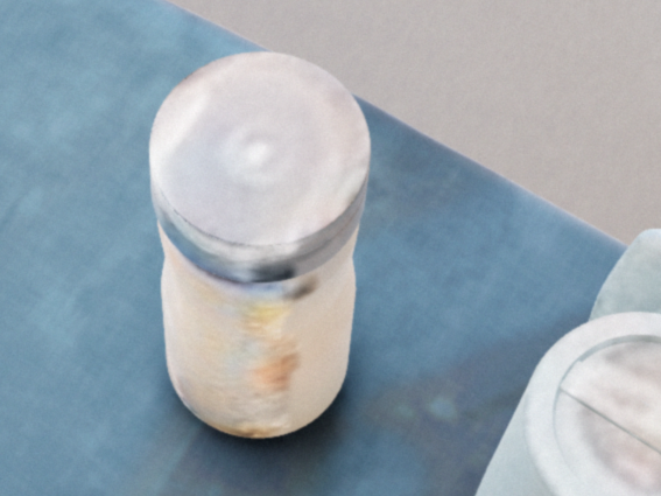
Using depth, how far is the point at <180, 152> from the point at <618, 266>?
5.7 inches
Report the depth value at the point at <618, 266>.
24.7 inches
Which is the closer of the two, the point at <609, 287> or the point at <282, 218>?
The point at <282, 218>
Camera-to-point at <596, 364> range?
22.9 inches
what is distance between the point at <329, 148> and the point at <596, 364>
3.7 inches
